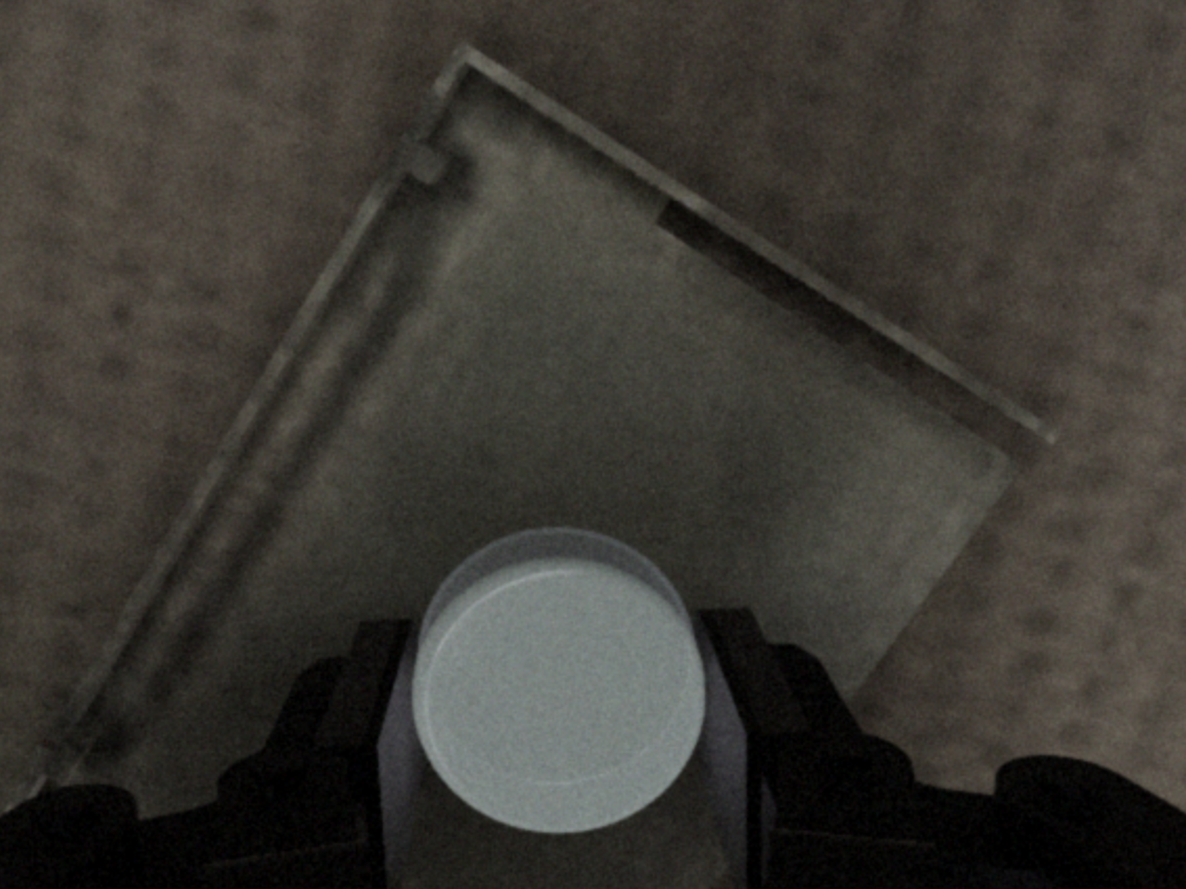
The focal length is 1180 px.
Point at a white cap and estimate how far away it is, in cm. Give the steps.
Pixel: (513, 662)
Edge pixels: (558, 527), (558, 832)
Apparent size = 832 - 527 = 305 px
Physical size: about 3.8 cm
Depth = focal length * physical size / apparent size = 1180 * 3.8 / 305 = 14.7 cm
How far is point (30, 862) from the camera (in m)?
0.10
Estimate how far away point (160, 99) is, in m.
0.17
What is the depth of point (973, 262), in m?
0.17
